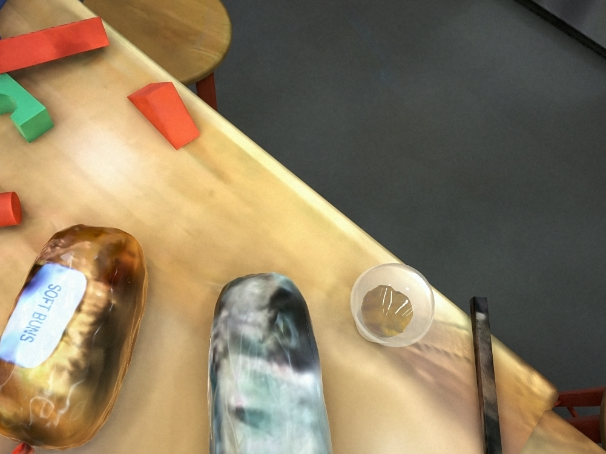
the wrapped loaf near 258,316–the point at 127,65 distance: 16.6 inches
farther object (the red triangle block near 180,122 | the wrapped loaf near 258,316): The red triangle block
range the small green arch block near 5,95 to the long dark bar near 487,394: 25.6 inches
camera range to the long dark bar near 487,394: 23.2 inches
the point at 331,76 or the point at 127,65 in front: The point at 127,65
depth of the small green arch block near 5,95: 25.3 inches
the long red block near 54,48 z-depth: 26.6 inches
Euclidean the red triangle block near 180,122–the long red block near 54,48: 7.1 inches
